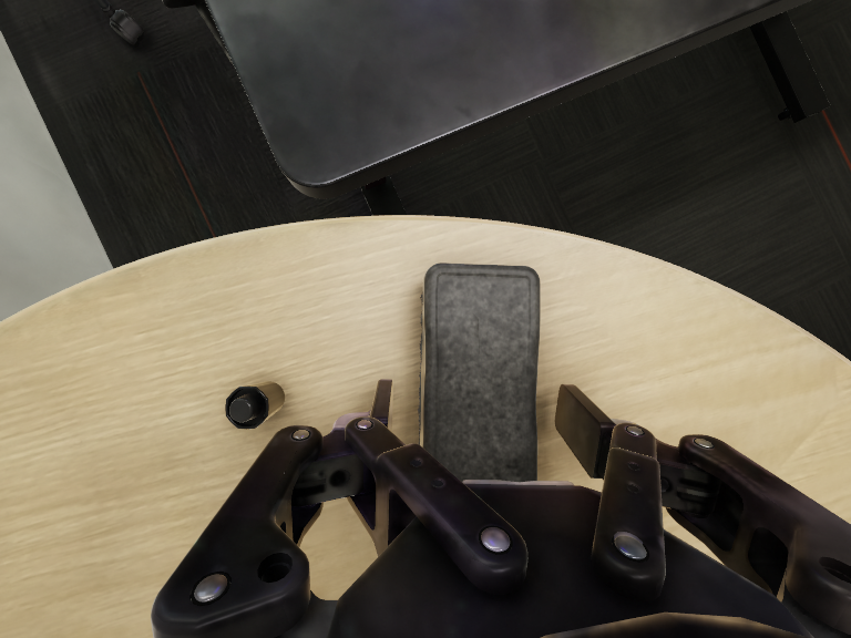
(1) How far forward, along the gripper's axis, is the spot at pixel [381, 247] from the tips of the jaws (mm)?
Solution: 24 millimeters
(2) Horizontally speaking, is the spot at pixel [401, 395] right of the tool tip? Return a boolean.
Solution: false
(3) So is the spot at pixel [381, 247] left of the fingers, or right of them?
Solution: left
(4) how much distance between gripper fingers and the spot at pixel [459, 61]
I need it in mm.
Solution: 158 millimeters
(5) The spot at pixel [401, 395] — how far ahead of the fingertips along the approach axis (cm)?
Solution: 0.5 centimeters
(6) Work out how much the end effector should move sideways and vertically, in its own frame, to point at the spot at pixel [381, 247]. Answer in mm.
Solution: 43 millimeters to the left, 67 millimeters up
